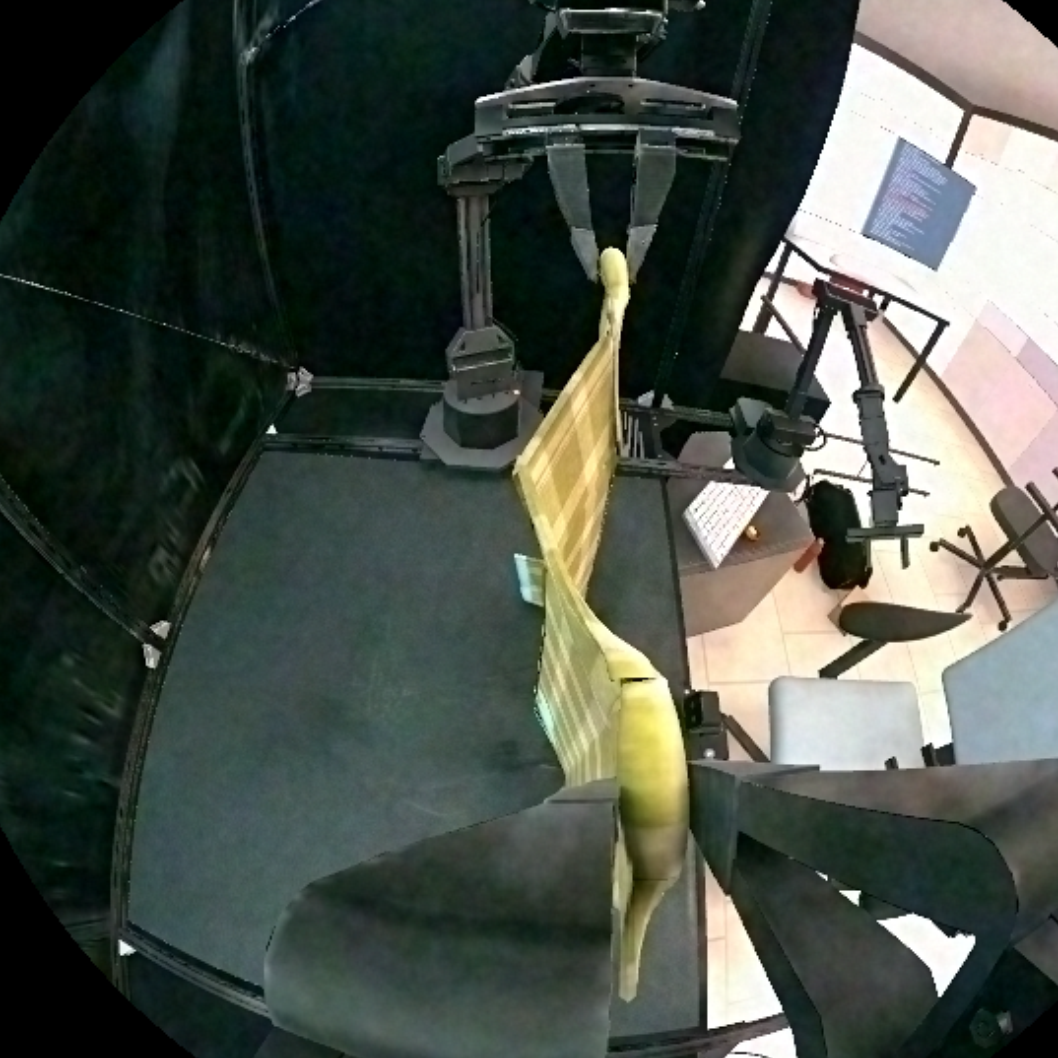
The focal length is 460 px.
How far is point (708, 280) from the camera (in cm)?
67.8
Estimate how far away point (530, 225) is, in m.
0.668
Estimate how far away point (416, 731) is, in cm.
47.4
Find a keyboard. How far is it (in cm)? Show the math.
Pixel: (714, 521)
Edges: (695, 498), (742, 531)
Size in pixels = √((742 - 695)² + (531 - 498)²) = 57 px
Actual size ≈ 13.7 cm
Distance = focal length × actual size / size in pixels = 460 × 13.7 / 57 = 110.6 cm
